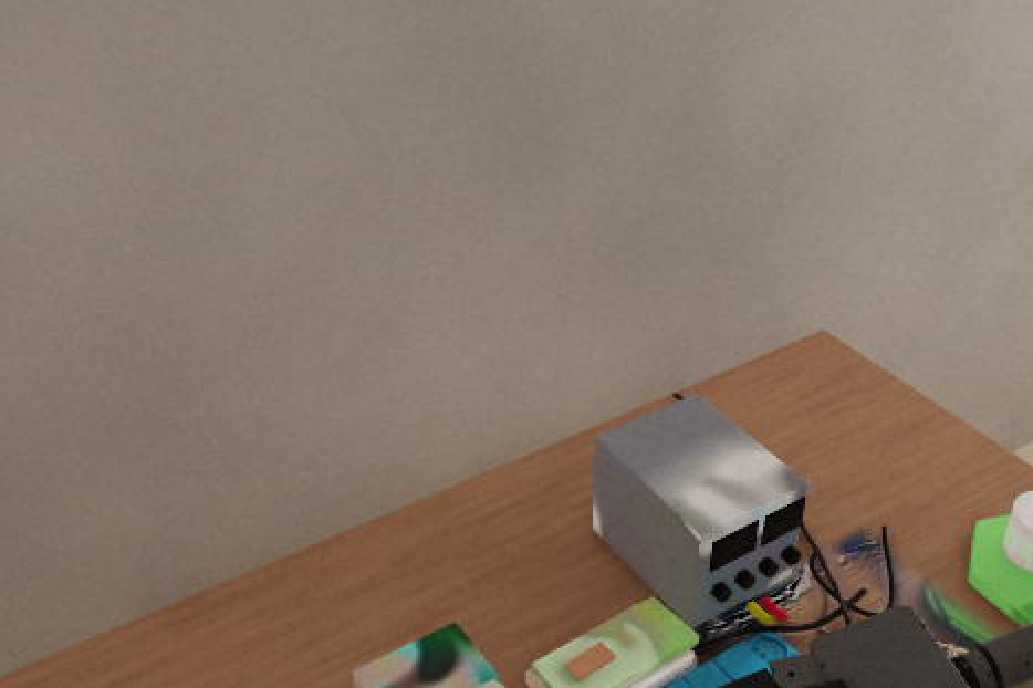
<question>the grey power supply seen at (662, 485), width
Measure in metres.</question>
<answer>The real width of the grey power supply seen at (662, 485) is roughly 0.26 metres.</answer>
